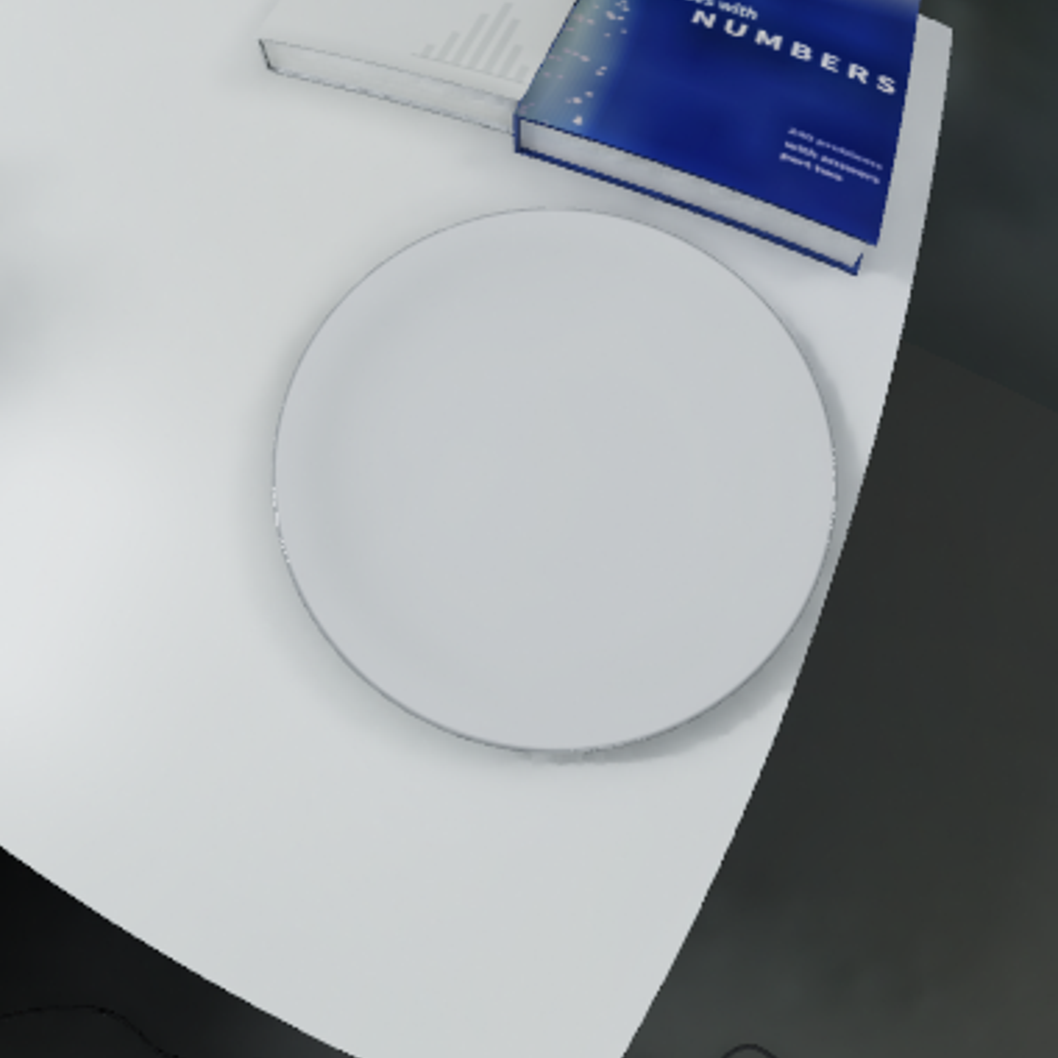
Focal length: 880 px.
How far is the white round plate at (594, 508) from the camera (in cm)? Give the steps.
Real span ≈ 28.4 cm
Edge pixels: (270, 481), (838, 481)
Span in pixels = 838 - 270 = 568 px
Depth = focal length · real span / span in pixels = 880 · 28.4 / 568 = 44.0 cm
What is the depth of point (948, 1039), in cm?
88.9
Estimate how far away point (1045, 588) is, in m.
1.061
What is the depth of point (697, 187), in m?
0.464
